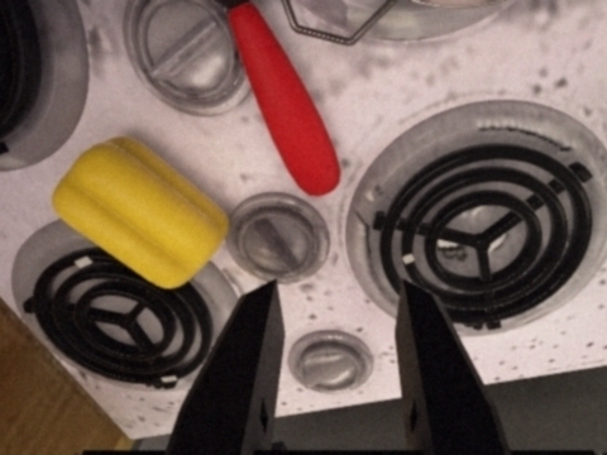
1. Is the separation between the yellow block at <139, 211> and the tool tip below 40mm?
no
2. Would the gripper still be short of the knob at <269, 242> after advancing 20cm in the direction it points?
no
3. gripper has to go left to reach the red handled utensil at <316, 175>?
yes
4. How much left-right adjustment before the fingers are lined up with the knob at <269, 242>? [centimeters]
3.5cm to the left
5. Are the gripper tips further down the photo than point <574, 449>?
no
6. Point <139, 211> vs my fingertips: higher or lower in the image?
higher
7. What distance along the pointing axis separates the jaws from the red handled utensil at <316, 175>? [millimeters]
76mm
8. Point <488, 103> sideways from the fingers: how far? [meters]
0.063m to the right
